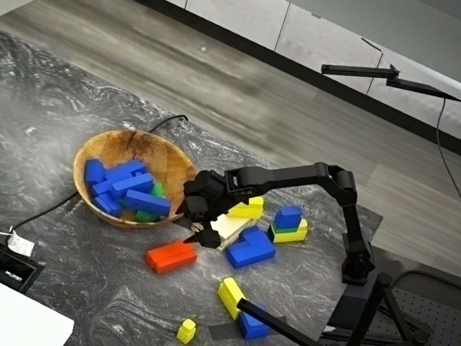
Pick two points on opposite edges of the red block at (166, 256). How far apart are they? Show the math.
Real span ~ 13.3 cm
Endpoints: (148, 263), (194, 248)
Span in the image = sqrt((194 - 148)**2 + (263 - 248)**2) = 48 px
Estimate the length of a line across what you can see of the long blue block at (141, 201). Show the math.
Real span ~ 12.7 cm
Endpoints: (124, 197), (170, 209)
Span in the image = sqrt((170 - 124)**2 + (209 - 197)**2) = 48 px
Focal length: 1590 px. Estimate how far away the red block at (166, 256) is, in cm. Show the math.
Depth = focal length * real span / span in the image = 1590 * 13.3 / 48 = 440.6 cm
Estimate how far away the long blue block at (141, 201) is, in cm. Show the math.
Depth = focal length * real span / span in the image = 1590 * 12.7 / 48 = 420.7 cm
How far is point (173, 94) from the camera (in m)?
6.11
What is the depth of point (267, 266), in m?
4.32
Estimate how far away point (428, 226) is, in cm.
591.0
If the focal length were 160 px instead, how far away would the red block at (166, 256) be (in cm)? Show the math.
Depth = focal length * real span / span in the image = 160 * 13.3 / 48 = 44.3 cm
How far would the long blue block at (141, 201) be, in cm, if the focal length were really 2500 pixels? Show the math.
Depth = focal length * real span / span in the image = 2500 * 12.7 / 48 = 661.5 cm
